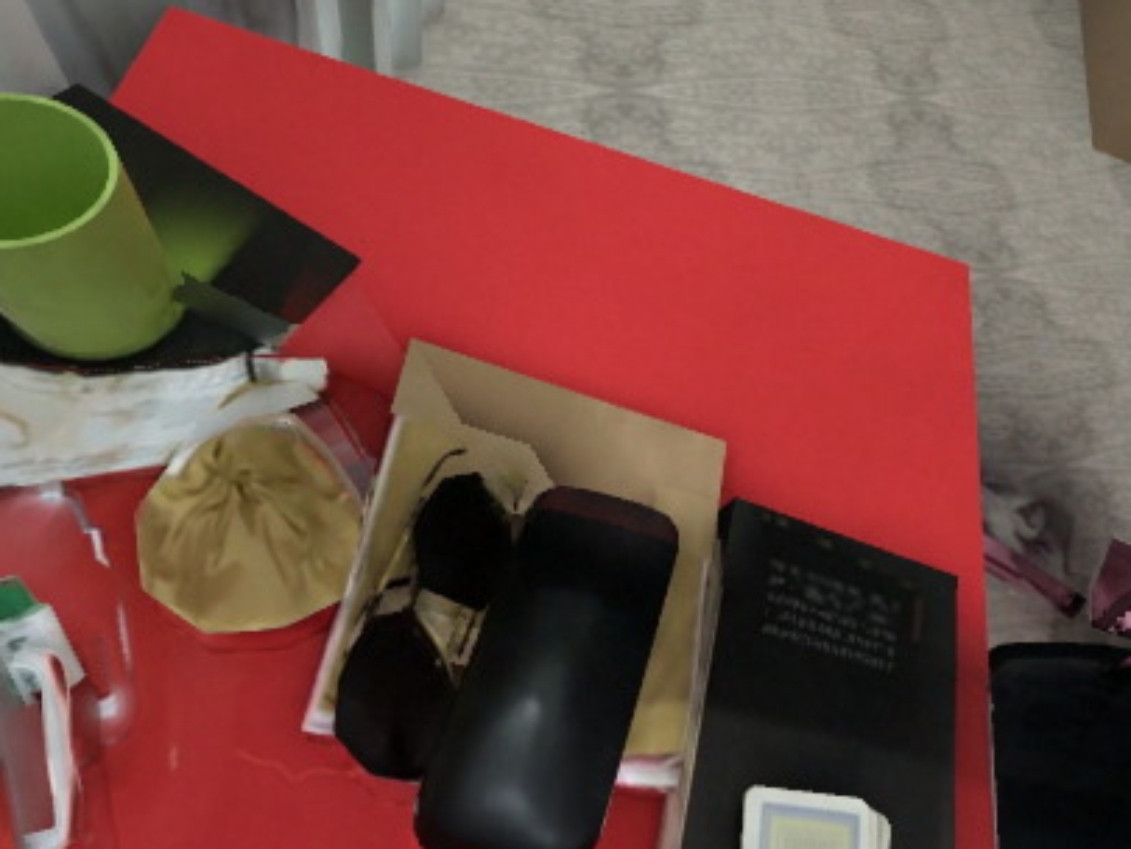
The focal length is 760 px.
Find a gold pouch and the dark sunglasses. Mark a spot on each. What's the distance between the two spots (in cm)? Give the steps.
Gold pouch: pixel (258, 523), depth: about 31.6 cm
Dark sunglasses: pixel (400, 733), depth: about 30.4 cm
Offset across the image: about 10.4 cm
Depth offset = 31.6 - 30.4 = 1.2 cm
Straight-line distance = sqrt(offset across the image^2 + depth offset^2) = sqrt(10.4^2 + 1.2^2) = 10.5 cm
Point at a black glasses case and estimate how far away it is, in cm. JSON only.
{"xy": [492, 805], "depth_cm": 28.6}
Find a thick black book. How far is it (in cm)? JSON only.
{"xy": [839, 694], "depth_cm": 36.9}
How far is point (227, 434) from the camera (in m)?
0.319
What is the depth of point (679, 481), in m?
0.403
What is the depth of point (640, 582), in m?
0.336
